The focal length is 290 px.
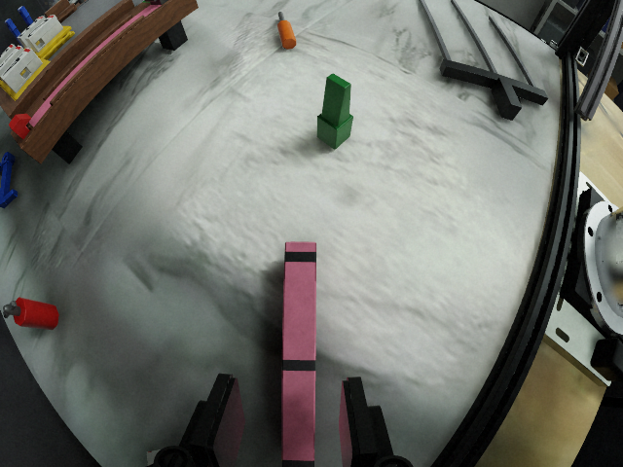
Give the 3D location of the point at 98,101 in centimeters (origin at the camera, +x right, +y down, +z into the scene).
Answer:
(-24.9, -15.5, 25.5)

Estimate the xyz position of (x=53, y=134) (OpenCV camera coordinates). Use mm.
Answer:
(-207, -79, 160)

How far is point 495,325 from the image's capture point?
178 millimetres

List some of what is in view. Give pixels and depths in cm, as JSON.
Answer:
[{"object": "tile", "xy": [52, 39], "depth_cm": 17.1}, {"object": "pink bar", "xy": [295, 343], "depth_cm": 14.8}, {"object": "small green block", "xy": [342, 121], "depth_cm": 19.8}]

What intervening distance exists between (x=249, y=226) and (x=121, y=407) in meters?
0.173

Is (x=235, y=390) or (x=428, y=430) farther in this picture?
(x=428, y=430)

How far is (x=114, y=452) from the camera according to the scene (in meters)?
0.145

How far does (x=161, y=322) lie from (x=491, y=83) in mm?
377

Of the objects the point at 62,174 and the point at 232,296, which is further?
the point at 62,174

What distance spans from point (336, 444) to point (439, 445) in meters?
0.073

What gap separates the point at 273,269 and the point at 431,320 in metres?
0.114

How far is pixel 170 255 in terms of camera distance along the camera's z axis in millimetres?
197

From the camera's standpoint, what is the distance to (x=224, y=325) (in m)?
0.182

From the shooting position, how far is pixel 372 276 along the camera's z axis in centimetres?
19.2

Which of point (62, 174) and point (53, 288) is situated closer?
point (53, 288)

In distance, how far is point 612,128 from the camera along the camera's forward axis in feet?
0.837

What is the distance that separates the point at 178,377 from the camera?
0.169 m

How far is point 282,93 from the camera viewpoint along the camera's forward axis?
24.4cm
